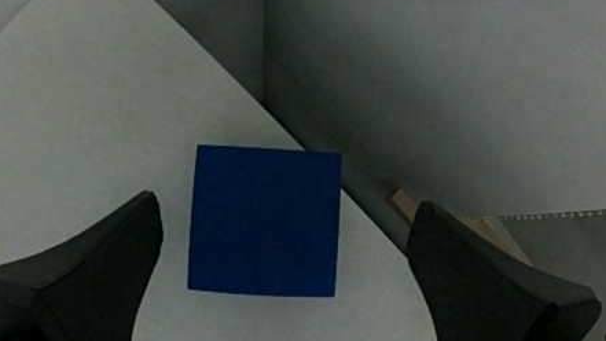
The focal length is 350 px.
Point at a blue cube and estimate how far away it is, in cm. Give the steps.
Location: (274, 200)
Edge pixels: (191, 217), (339, 226)
Apparent span = sqrt((339 - 191)^2 + (226 - 217)^2) = 148 px
Real span: about 5.0 cm
Depth = focal length * real span / apparent span = 350 * 5.0 / 148 = 11.8 cm
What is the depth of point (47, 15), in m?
0.174
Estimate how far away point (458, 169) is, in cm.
37.6
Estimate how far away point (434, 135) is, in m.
0.367
